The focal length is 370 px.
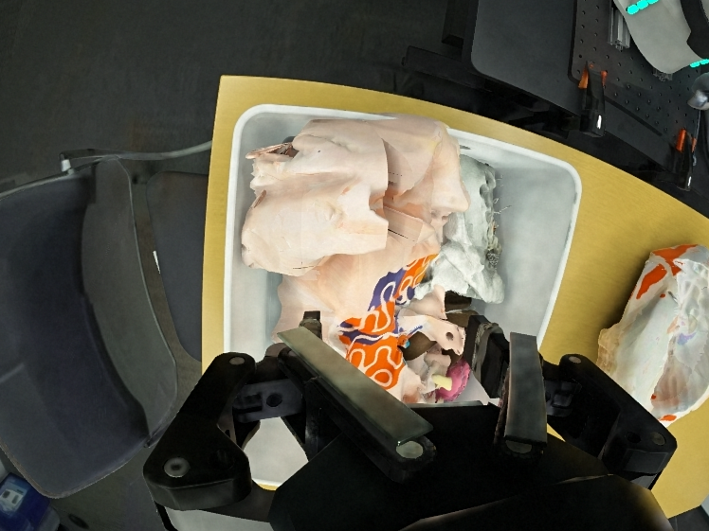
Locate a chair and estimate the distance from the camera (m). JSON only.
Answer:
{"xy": [34, 340], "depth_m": 0.377}

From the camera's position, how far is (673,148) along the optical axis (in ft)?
1.465

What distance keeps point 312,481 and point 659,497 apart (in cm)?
133.7

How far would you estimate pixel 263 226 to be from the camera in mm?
258

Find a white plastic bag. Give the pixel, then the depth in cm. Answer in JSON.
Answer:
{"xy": [697, 345], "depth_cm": 44.8}

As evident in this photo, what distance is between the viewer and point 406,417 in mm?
73

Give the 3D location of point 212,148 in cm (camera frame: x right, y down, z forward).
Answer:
(-16.4, -14.2, 40.0)

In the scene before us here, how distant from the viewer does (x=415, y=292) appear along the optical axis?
0.381 meters

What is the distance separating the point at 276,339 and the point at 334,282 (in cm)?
15.2

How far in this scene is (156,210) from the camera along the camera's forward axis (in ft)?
2.080

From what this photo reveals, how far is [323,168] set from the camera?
0.217 meters

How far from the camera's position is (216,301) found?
0.455m

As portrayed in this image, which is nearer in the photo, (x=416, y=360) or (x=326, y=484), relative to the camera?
(x=326, y=484)

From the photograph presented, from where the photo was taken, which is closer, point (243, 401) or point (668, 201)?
point (243, 401)

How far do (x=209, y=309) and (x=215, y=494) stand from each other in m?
0.429

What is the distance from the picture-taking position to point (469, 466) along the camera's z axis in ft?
0.234

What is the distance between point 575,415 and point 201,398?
0.435 feet

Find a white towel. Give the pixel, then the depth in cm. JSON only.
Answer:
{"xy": [477, 279], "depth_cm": 37.2}

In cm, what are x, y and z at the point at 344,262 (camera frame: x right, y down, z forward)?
(-0.8, -0.2, 30.4)

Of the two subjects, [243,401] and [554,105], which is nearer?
[243,401]
